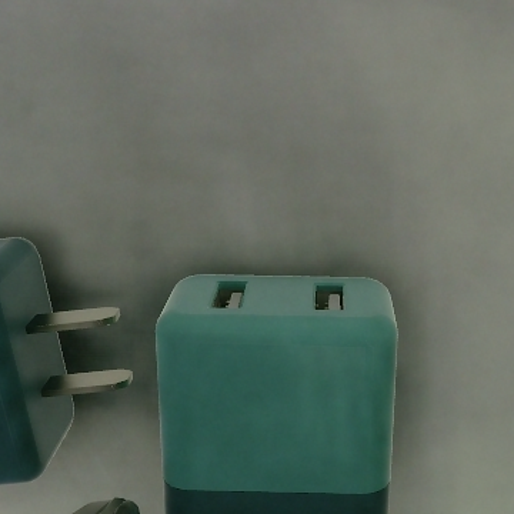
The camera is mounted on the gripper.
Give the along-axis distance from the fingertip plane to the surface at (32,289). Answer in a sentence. Counting only the direction the gripper points, the surface at (32,289) is ahead of the jaw tips by 30mm.
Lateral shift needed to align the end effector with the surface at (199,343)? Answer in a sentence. With respect to the gripper tips, the lateral displacement of the surface at (199,343) is 16mm to the left.
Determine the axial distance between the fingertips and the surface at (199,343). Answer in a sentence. Ignoring sideways offset, the surface at (199,343) is ahead of the fingertips along the gripper's pointing direction by 14mm.
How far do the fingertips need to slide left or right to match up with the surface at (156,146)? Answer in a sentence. Laterally, the surface at (156,146) lies away from the gripper tips by 27mm to the left.
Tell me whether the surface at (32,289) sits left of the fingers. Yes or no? yes
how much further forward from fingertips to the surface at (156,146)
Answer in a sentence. The approach-axis offset between the TCP and the surface at (156,146) is 49mm.
